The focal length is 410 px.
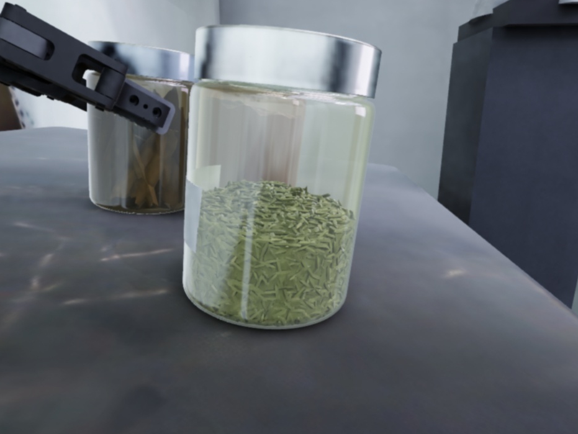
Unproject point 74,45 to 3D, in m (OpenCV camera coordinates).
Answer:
(-0.107, -0.086, 0.207)

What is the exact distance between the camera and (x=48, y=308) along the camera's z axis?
0.17 meters

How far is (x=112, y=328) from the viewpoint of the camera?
160 millimetres

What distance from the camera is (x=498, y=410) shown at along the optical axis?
0.14m

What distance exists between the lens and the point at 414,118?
205.6 cm

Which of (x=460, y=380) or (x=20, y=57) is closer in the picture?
(x=460, y=380)

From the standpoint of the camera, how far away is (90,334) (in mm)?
155

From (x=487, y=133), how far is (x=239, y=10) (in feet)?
5.95

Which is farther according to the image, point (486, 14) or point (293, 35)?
point (486, 14)

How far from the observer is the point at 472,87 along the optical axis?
50.3cm

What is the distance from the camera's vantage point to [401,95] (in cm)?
203.2

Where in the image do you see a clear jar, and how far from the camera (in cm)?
(261, 143), 14.7 cm

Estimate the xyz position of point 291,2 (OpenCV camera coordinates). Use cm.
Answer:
(1.2, -101.4, 195.9)

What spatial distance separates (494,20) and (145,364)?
509mm

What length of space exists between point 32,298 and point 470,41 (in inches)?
21.20

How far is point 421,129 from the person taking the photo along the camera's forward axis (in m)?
2.07

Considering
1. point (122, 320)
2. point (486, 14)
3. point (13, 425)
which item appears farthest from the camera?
point (486, 14)

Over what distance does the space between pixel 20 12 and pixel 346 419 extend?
0.22m
